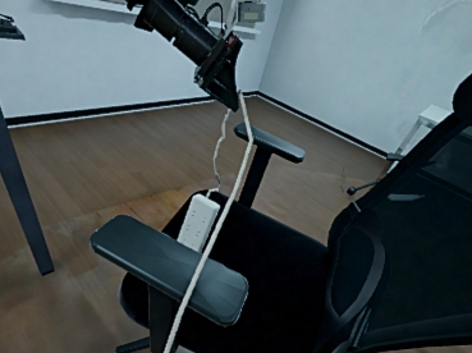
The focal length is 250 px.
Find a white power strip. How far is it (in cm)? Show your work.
Pixel: (204, 221)
Edge pixels: (185, 217), (210, 228)
Apparent size = sqrt((210 - 185)^2 + (228 - 217)^2) = 27 px
Physical size: about 7.5 cm
Distance from the camera = focal length * physical size / apparent size = 250 * 7.5 / 27 = 69.4 cm
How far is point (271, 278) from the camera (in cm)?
72.4
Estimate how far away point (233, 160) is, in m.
2.279
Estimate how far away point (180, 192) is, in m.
1.764
